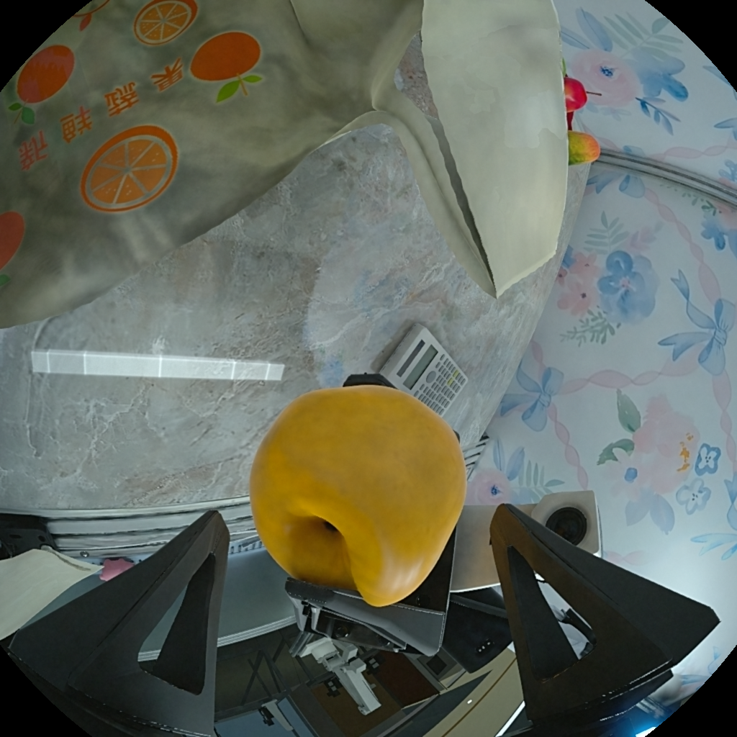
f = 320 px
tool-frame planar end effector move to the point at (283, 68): left 0.044 meters and up 0.202 meters
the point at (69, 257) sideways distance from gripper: left 0.135 meters
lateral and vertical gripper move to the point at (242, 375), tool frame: left 0.099 meters and down 0.025 meters
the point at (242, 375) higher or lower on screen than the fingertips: higher
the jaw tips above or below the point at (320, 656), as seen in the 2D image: above
